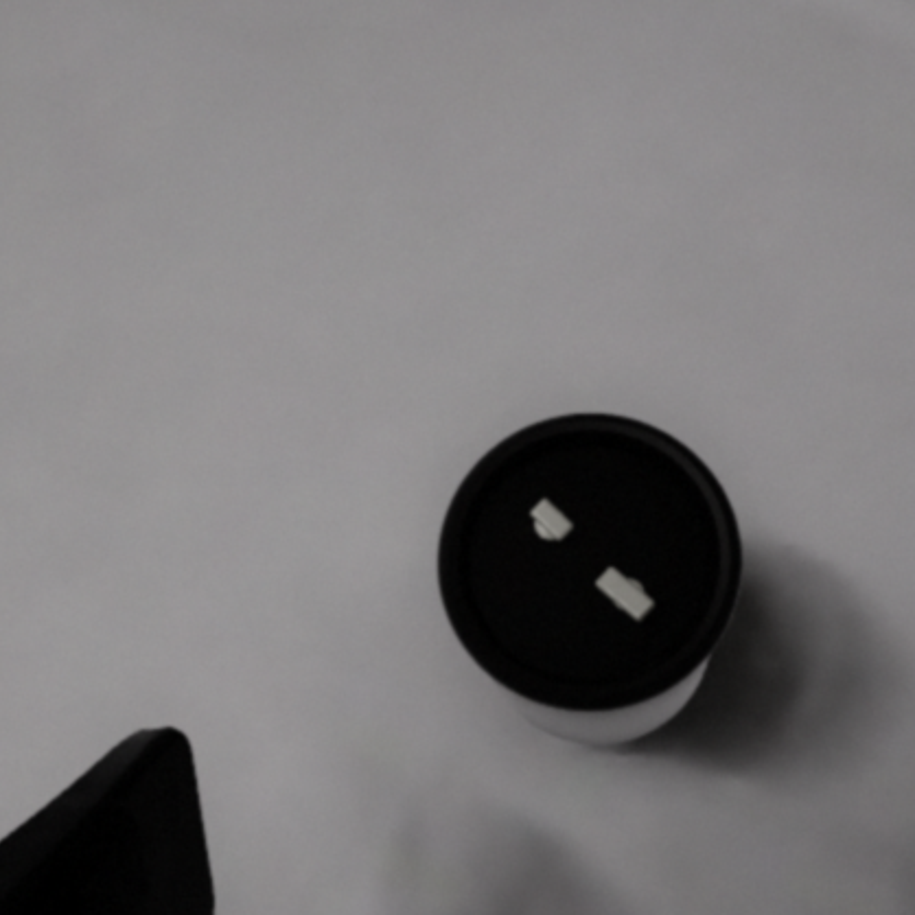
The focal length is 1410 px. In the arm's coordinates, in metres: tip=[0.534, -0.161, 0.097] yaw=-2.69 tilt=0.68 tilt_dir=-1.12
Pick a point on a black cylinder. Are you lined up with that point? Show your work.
Black cylinder: pixel (649, 585)
Going straight down, the gripper lands at: (610, 821)
Error right in the picture ~ 0.004 m
Error up in the picture ~ 0.020 m
Picture right, in the arm's axes = (cos(yaw), sin(yaw)) = (cos(-2.69), sin(-2.69)) = (-0.900, -0.436)
Picture up, in the arm's axes = (-sin(yaw), cos(yaw)) = (0.436, -0.900)
Move = error right * picture right + error up * picture up = 0.004 * (-0.900, -0.436) + 0.020 * (0.436, -0.900) = (0.005, -0.020) m
Goal = tip + move = (0.534, -0.161) + (0.005, -0.020) = (0.539, -0.181) m
Length of the move = sqrt(0.005**2 + (-0.020)**2) = 0.021 m
Lined up (within 0.02 m)? 0.021 >= 0.02, so no
